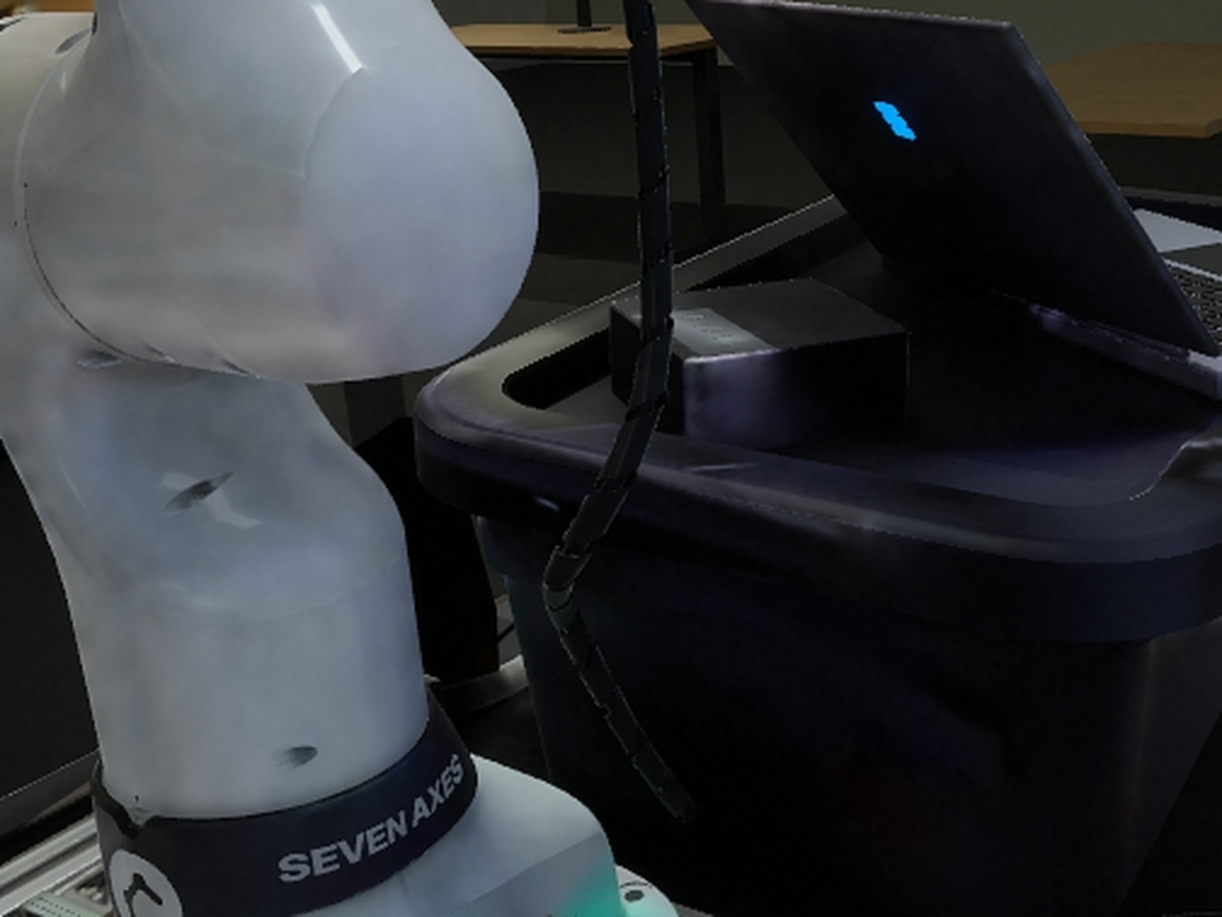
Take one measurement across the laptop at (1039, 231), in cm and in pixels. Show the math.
Physical size ≈ 29.2 cm
Opposite edges: (799, 2), (1215, 400)
Size in the image = √((1215 − 799)² + (400 − 2)²) = 576 px
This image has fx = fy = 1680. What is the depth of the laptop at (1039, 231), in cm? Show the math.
Distance = focal length × physical size / size in the image = 1680 × 29.2 / 576 = 85.2 cm
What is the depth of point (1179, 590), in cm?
64.5
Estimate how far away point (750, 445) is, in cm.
77.9
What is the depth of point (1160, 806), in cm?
80.1
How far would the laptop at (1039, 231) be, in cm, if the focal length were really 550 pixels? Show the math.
Distance = focal length × physical size / size in the image = 550 × 29.2 / 576 = 27.9 cm
